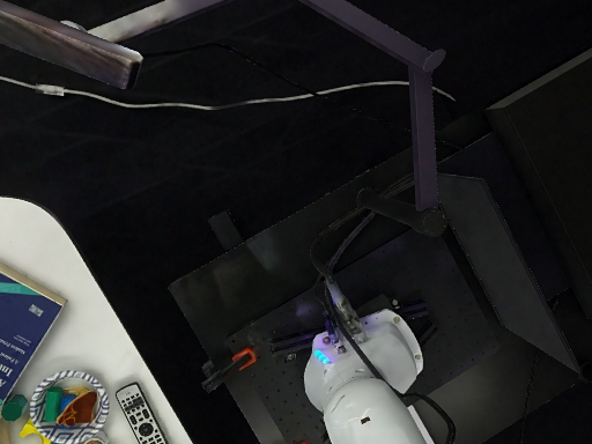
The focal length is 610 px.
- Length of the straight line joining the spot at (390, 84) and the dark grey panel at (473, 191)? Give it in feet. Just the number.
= 4
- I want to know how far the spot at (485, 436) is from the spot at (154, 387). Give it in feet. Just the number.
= 2
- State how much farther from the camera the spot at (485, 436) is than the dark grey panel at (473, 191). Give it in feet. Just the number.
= 1
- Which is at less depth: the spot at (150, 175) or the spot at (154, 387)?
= spot at (154, 387)
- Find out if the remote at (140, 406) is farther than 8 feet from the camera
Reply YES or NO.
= NO
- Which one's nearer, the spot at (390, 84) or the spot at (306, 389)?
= spot at (306, 389)
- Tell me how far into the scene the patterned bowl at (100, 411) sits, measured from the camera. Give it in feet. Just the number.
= 4
